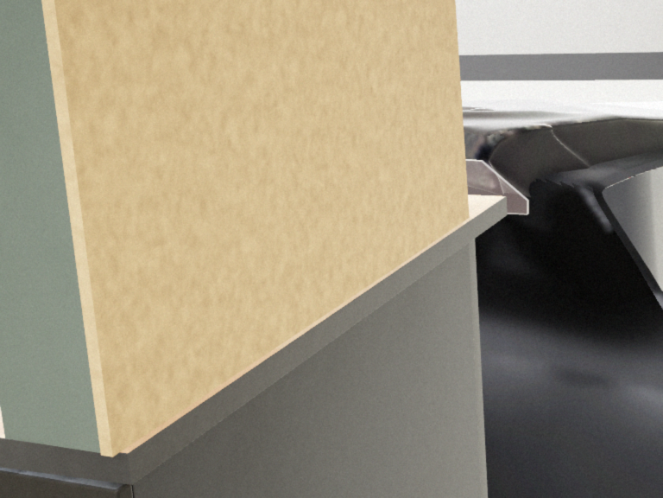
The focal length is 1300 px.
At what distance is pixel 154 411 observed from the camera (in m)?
0.466

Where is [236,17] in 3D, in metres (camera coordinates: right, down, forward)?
(-0.037, -0.089, 0.501)

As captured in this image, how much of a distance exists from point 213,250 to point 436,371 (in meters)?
0.238

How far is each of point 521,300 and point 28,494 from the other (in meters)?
0.550

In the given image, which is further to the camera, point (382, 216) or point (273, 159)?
point (382, 216)

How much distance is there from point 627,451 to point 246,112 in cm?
55.6

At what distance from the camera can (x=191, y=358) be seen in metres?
0.486

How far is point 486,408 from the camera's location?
987 millimetres

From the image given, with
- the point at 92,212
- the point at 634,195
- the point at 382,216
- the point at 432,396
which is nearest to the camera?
the point at 92,212

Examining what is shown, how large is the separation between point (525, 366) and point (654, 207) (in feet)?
0.965

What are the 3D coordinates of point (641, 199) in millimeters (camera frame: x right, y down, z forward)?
(270, -43, 1133)

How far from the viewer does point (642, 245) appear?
113.7 cm

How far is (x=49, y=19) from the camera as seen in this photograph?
40.9 cm

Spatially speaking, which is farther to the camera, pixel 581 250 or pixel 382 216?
pixel 581 250

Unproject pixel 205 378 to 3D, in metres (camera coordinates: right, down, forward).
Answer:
(-0.048, 0.049, 0.496)

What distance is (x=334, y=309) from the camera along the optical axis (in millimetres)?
587

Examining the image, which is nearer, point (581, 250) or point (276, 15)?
point (276, 15)

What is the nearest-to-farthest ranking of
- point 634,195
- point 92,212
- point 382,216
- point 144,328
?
point 92,212 → point 144,328 → point 382,216 → point 634,195

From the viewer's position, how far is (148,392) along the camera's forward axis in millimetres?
463

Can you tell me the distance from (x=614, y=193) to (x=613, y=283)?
15.7 cm

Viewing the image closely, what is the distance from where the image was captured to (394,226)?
2.107 ft

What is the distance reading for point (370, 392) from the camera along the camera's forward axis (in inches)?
24.71

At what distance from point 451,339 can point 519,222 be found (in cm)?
24.6
